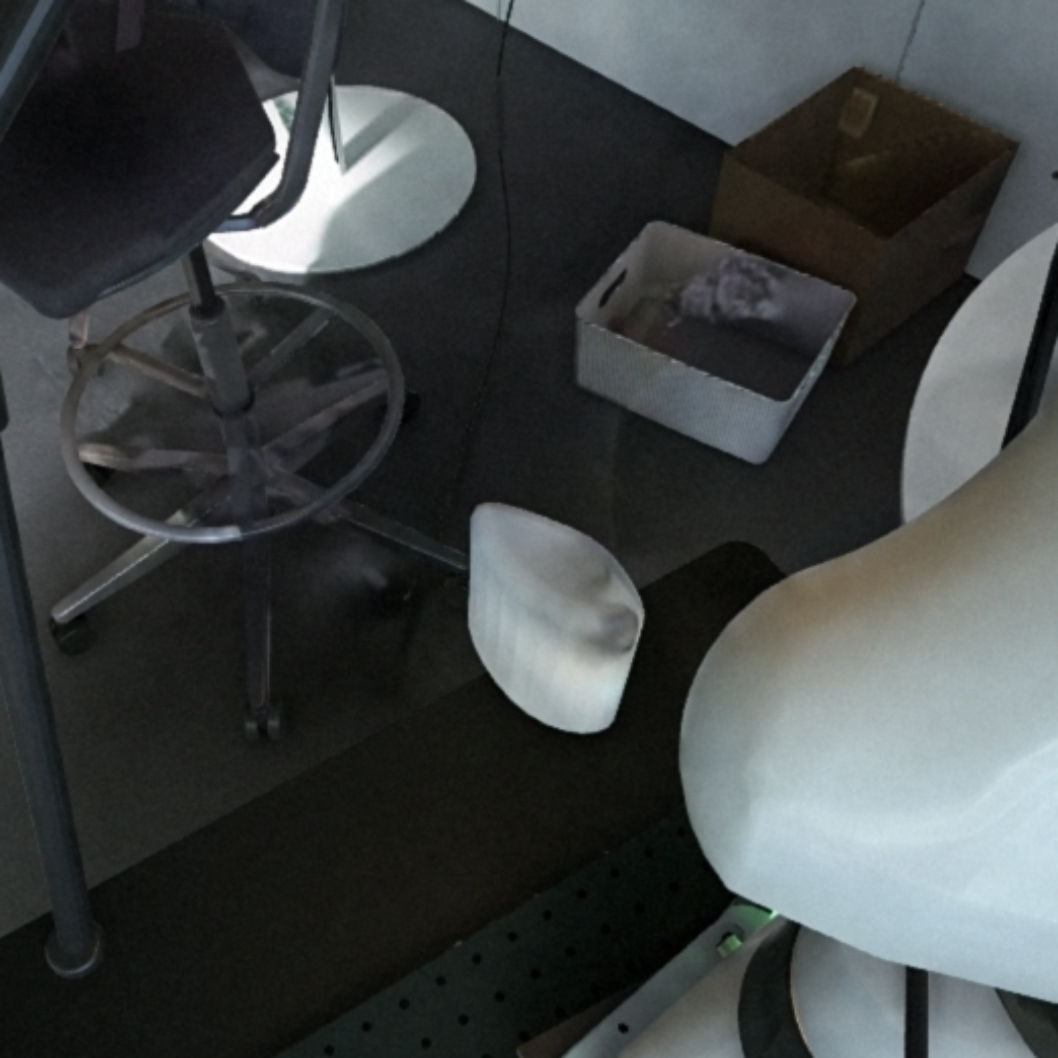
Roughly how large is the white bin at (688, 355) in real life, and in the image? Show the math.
Real size ≈ 40.3 cm
Opposite edges: (592, 285), (814, 382)
Size in pixels = √((814 − 592)² + (382 − 285)²) = 242 px
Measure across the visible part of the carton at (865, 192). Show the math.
Real size ≈ 43.6 cm
Opposite edges: (787, 111), (952, 281)
Size in pixels = √((952 − 787)² + (281 − 111)²) = 237 px
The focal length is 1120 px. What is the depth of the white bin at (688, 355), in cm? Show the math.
Depth = focal length × real size ÷ size in pixels = 1120 × 40.3 ÷ 242 = 186.5 cm
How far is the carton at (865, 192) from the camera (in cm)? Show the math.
Depth = focal length × real size ÷ size in pixels = 1120 × 43.6 ÷ 237 = 206.0 cm
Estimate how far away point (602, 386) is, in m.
1.96
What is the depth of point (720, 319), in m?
2.06
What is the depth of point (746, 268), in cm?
195.0
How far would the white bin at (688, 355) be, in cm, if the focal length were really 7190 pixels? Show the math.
Depth = focal length × real size ÷ size in pixels = 7190 × 40.3 ÷ 242 = 1197.3 cm
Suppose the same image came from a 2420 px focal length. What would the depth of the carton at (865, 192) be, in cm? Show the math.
Depth = focal length × real size ÷ size in pixels = 2420 × 43.6 ÷ 237 = 445.2 cm
